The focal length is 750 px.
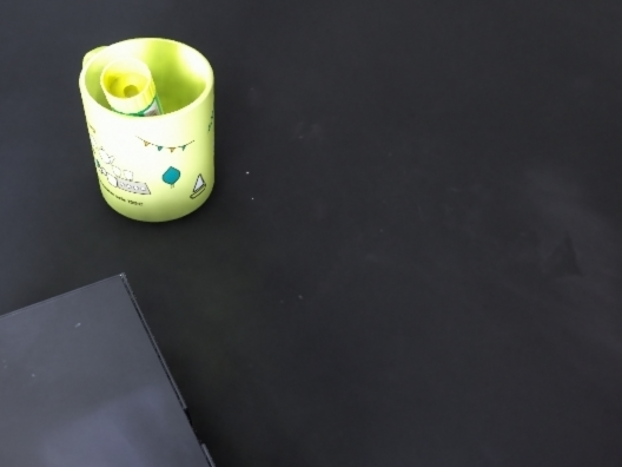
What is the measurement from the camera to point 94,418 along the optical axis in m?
0.350

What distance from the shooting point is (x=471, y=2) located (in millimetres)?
746

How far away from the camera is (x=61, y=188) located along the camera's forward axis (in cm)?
54.5

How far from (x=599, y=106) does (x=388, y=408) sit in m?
0.357

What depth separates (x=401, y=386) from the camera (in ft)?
1.513

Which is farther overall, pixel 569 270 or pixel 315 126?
pixel 315 126

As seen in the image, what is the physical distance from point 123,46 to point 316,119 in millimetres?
174

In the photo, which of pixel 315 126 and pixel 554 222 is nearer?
pixel 554 222

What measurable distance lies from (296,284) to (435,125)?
0.668ft

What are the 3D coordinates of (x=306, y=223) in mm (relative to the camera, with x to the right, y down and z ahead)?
(-3, -7, 542)

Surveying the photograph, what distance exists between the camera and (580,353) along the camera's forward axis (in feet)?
1.600

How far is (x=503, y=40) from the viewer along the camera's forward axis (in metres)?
0.708

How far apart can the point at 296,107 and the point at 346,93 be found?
0.048 m

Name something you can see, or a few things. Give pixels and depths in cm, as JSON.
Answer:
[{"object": "yellow-green cup", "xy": [139, 155], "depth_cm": 47.9}, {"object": "glue stick", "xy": [133, 77], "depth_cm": 46.6}]

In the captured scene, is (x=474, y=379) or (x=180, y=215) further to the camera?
(x=180, y=215)

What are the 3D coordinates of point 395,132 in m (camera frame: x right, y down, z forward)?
(0.068, -0.082, 0.613)

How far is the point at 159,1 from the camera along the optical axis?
0.709 metres

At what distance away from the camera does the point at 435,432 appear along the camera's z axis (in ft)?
1.453
